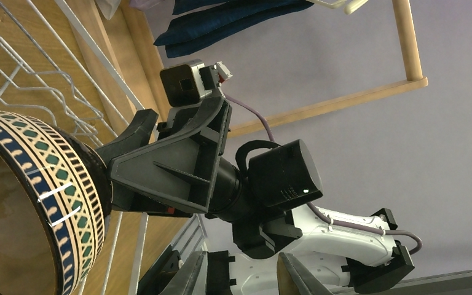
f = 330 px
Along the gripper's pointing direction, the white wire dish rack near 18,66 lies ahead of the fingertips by 12.2 inches.
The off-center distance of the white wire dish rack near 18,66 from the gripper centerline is 10.7 inches to the left.
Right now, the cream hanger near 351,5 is 15.0 inches from the gripper tips.
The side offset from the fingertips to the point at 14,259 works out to 5.6 inches to the left.
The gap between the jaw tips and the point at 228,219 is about 9.8 inches.
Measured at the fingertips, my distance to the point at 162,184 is 5.1 inches.
